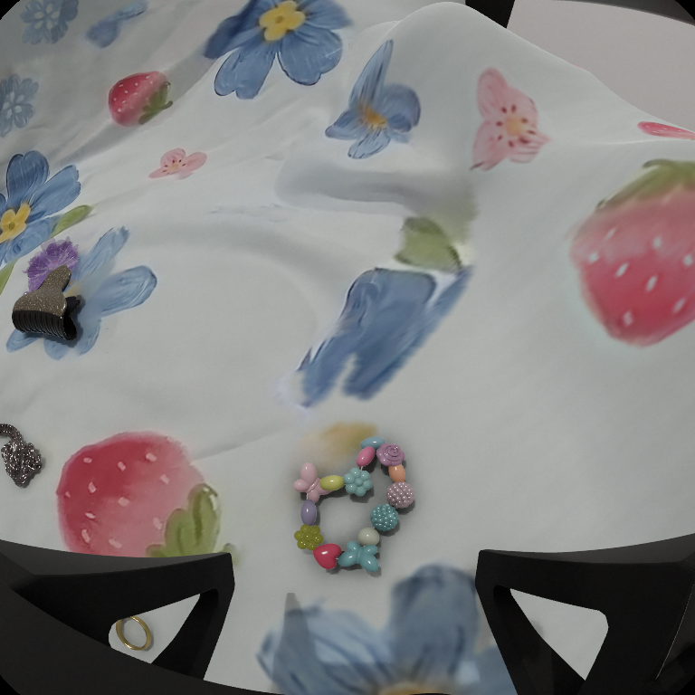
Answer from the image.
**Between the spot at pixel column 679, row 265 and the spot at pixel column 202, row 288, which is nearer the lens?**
The spot at pixel column 679, row 265

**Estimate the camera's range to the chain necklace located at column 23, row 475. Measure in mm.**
133 millimeters

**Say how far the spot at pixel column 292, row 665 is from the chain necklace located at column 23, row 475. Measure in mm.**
207 millimeters

